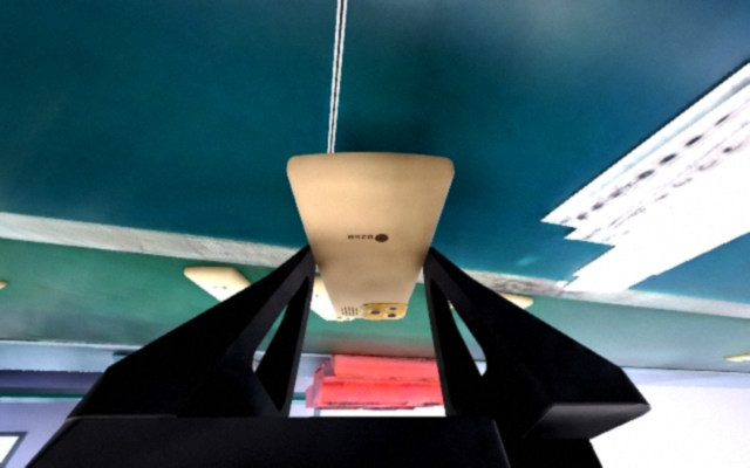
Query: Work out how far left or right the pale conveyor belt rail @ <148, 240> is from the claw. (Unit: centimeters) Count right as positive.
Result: -19.6
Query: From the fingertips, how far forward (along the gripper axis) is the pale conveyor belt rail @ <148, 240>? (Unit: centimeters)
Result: 7.9
